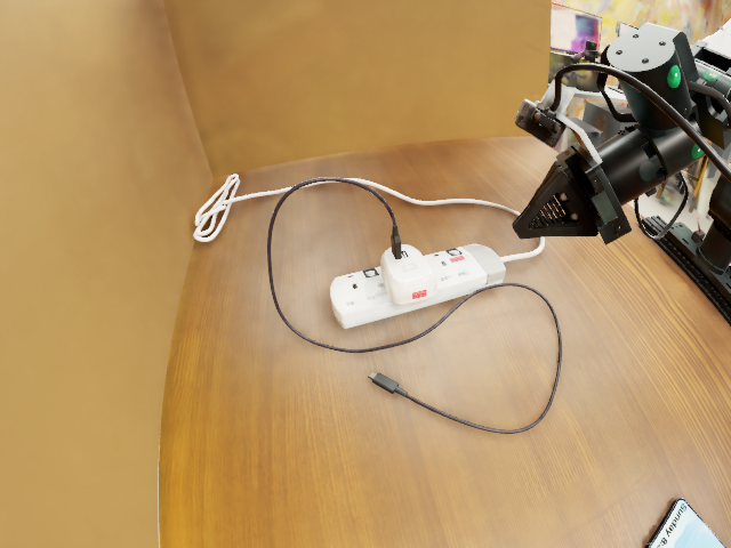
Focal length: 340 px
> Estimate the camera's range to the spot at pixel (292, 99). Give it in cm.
Somewhere near 61.3cm.
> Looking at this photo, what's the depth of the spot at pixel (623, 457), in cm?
It's roughly 21.7cm from the lens.
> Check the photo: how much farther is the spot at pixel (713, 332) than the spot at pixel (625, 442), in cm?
6.1cm more distance.
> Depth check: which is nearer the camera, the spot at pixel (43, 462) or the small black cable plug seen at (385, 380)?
Should be the spot at pixel (43, 462).
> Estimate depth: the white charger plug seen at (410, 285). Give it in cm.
The camera is 32.4cm from the white charger plug seen at (410, 285).
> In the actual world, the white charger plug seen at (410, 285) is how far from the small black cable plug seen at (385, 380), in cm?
9.4cm or so.
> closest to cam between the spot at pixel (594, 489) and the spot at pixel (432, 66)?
Pretty sure it's the spot at pixel (594, 489).
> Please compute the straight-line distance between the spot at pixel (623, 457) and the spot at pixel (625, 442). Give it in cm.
The distance is about 1.6cm.
